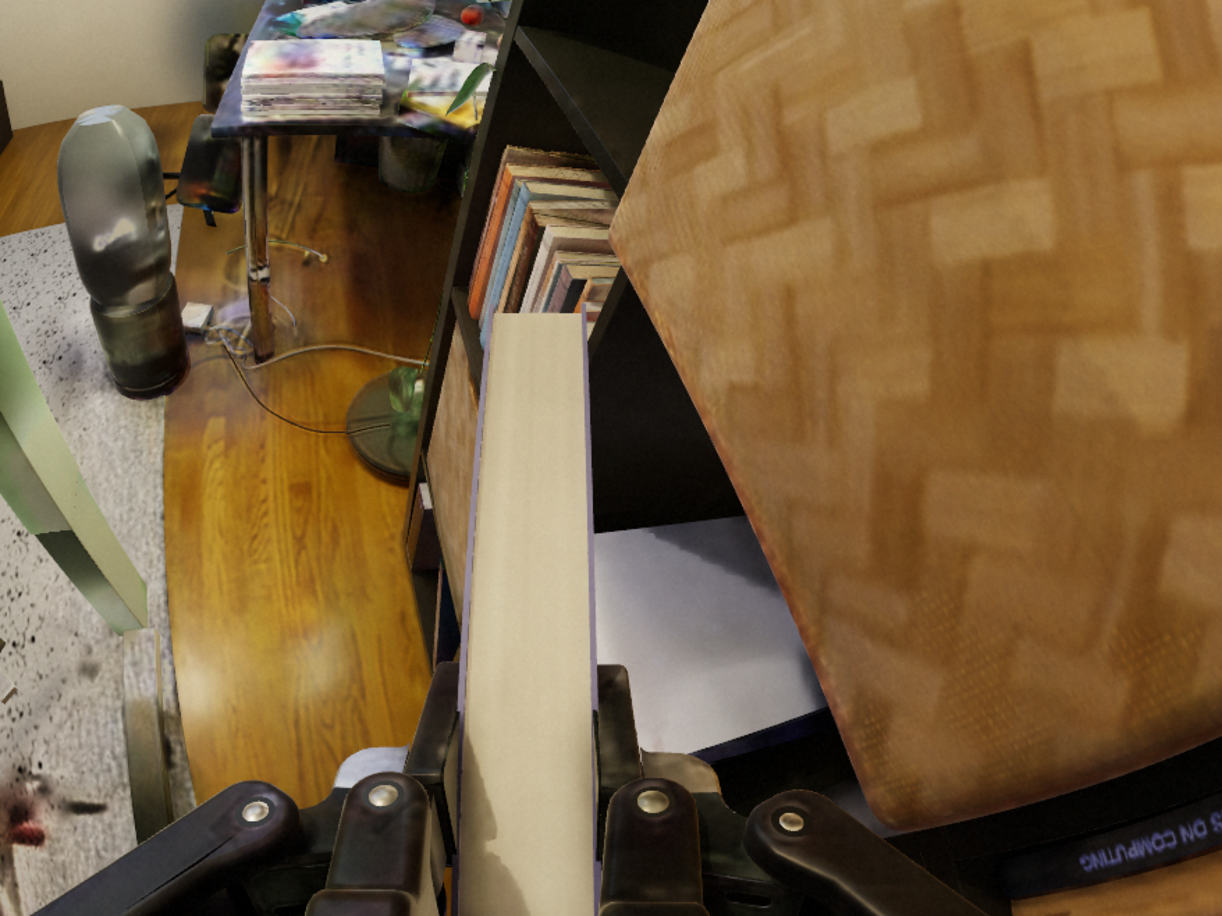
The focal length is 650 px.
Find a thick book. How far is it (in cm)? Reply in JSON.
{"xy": [532, 819], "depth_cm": 10.0}
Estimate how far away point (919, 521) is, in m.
0.167
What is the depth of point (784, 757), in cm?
57.9
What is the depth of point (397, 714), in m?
1.205
